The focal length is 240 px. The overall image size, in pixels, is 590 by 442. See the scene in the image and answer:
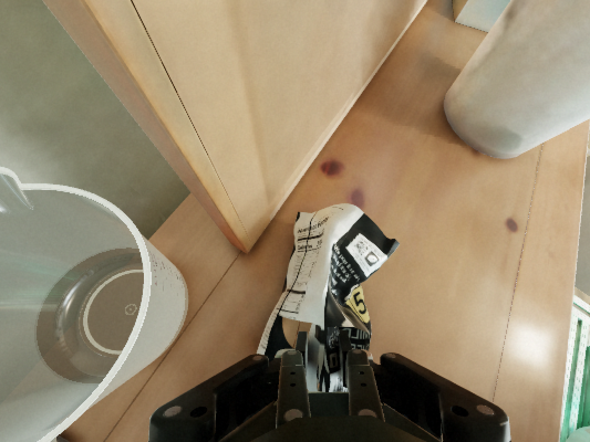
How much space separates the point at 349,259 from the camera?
0.597ft

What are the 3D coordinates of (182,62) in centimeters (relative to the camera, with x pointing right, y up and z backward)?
(-3.6, 5.2, -8.3)

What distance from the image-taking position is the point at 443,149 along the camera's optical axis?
0.34m

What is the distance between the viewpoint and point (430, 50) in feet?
1.36

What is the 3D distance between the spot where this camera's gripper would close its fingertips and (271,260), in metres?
0.11

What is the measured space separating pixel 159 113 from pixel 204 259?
196 mm

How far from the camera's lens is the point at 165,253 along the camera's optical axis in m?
0.26

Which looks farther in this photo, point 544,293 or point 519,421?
point 544,293

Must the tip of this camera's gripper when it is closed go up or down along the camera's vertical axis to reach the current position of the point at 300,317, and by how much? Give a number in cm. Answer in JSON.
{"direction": "up", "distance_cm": 2.5}

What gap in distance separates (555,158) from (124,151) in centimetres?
59.1

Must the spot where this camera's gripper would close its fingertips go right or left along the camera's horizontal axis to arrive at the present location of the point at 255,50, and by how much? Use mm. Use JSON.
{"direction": "left", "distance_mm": 39}

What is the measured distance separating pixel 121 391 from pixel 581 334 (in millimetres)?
644

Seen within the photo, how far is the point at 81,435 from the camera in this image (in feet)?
0.68

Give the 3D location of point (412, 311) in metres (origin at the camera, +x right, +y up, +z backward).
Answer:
(0.133, -0.101, -0.259)

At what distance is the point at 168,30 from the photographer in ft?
0.24

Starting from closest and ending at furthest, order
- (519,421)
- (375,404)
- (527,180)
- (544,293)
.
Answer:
(375,404)
(519,421)
(544,293)
(527,180)

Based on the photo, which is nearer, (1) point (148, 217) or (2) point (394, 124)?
(1) point (148, 217)

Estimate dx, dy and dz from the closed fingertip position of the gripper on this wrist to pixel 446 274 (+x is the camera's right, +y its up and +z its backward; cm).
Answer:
(16.3, 2.9, -9.6)

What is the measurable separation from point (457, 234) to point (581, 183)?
26.5 centimetres

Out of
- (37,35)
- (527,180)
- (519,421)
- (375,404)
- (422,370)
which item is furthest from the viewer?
(527,180)

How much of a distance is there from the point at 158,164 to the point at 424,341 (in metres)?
0.34

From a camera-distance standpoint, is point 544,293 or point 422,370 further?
point 544,293

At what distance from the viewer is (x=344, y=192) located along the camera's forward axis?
0.988ft

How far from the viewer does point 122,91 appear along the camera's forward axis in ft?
0.28

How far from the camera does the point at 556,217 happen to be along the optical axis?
318 mm

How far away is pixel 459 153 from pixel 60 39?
0.43 metres

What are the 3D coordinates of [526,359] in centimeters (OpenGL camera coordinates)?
(26.5, -15.8, -25.0)
